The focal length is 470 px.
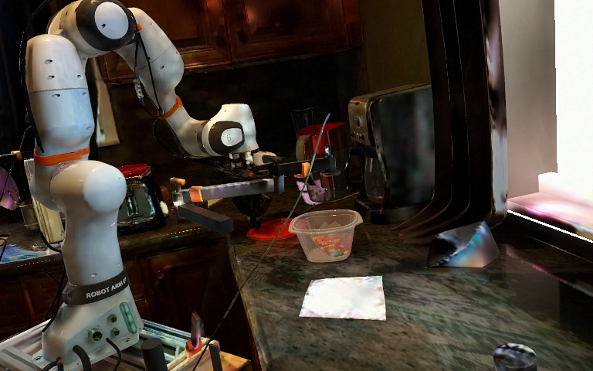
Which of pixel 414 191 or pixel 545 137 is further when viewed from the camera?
pixel 414 191

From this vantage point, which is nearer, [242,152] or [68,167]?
[68,167]

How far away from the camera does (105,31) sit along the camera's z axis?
88.8 centimetres

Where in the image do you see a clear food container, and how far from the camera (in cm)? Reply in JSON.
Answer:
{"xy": [318, 243], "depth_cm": 106.5}

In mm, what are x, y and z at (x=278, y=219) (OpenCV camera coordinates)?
(-54, 102, 1389)

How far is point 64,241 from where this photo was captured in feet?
3.07

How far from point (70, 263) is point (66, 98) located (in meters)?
0.33

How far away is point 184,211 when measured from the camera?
791 millimetres

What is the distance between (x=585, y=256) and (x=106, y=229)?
0.95m

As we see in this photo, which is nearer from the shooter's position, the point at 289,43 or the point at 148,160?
the point at 289,43

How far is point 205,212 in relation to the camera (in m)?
0.74

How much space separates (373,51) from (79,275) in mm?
1260

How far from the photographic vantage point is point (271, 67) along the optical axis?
2.11 metres

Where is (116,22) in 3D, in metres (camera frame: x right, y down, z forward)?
(-0.344, -0.313, 0.897)

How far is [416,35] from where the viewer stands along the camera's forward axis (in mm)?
1398

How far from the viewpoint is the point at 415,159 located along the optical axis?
1264 mm

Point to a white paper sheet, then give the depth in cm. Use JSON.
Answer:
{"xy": [345, 303], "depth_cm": 87.8}

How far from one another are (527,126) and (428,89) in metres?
0.26

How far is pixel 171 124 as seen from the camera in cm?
122.1
